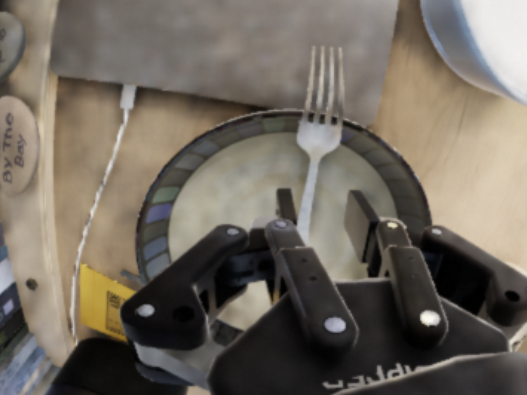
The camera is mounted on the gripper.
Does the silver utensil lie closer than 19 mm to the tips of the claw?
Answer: No.
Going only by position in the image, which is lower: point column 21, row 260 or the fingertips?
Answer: Point column 21, row 260.
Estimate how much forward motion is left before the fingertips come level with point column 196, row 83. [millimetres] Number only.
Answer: 68
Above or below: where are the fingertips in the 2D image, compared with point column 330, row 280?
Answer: Above.
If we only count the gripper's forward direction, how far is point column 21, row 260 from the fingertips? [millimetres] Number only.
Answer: 63
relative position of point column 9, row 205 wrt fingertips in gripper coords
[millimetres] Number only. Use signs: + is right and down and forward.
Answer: (-271, +44, +68)
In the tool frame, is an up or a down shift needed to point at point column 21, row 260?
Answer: down
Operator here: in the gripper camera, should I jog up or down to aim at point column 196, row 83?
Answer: up
